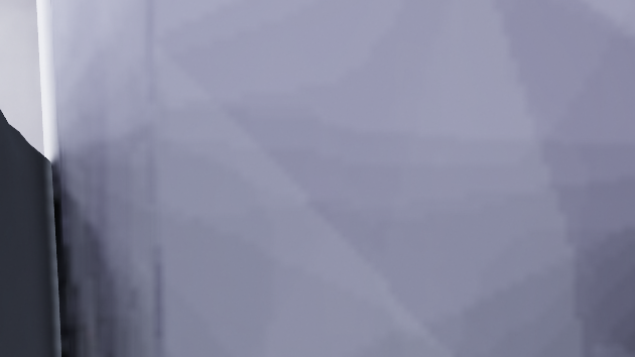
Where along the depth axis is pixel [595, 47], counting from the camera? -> Around 6.0 centimetres.
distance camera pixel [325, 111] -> Around 6.1 centimetres.
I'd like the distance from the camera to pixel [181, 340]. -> Around 6.3 centimetres.
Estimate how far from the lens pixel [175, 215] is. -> Around 6.2 centimetres.
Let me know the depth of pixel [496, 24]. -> Around 6.0 centimetres.
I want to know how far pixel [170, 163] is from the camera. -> Around 6.1 centimetres.
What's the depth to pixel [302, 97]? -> Around 6.1 centimetres.
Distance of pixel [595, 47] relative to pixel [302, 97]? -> Around 1.5 centimetres.
